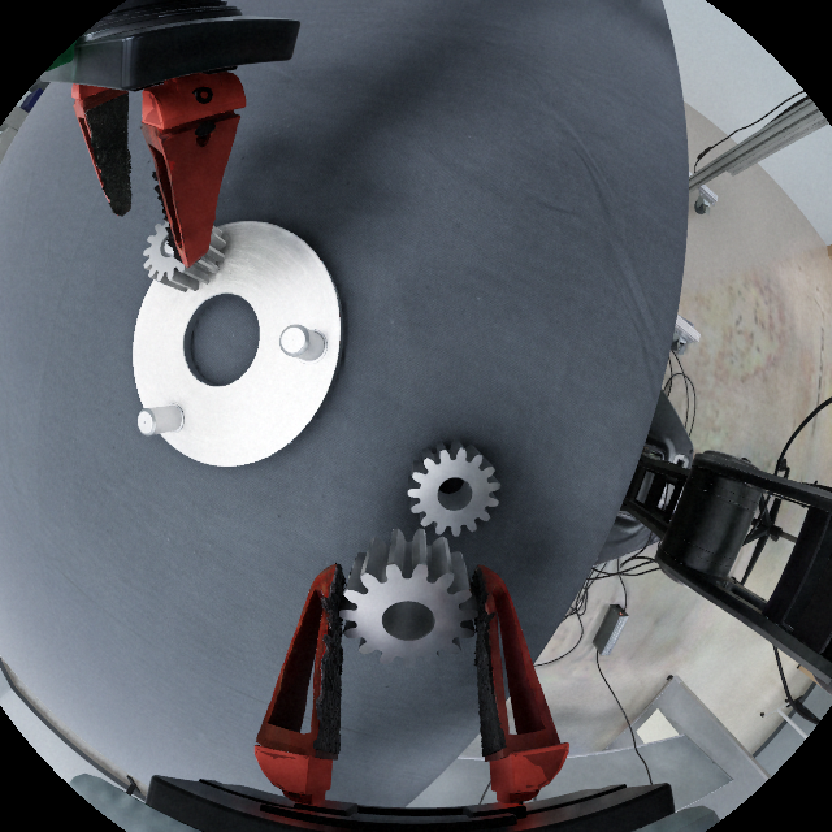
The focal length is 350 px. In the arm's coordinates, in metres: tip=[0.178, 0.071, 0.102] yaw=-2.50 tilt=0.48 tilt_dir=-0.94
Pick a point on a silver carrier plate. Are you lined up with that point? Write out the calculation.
Silver carrier plate: at (311, 355)
Spot straight below the gripper: (411, 510)
Gap right in the image ≈ -0.044 m
Gap up in the image ≈ 0.079 m
Image right, in the arm's axes = (cos(yaw), sin(yaw)) = (cos(-2.50), sin(-2.50)) = (-0.801, -0.598)
Image up, in the arm's axes = (-sin(yaw), cos(yaw)) = (0.598, -0.801)
Move = gap right × image right + gap up × image up = -0.044 × (-0.801, -0.598) + 0.079 × (0.598, -0.801) = (0.082, -0.037) m
New position = tip + move = (0.178, 0.071) + (0.082, -0.037) = (0.260, 0.034) m
Length of the move = √(0.082² + (-0.037)²) = 0.090 m
Lined up (within 0.02 m)? 0.090 ≥ 0.02, so no
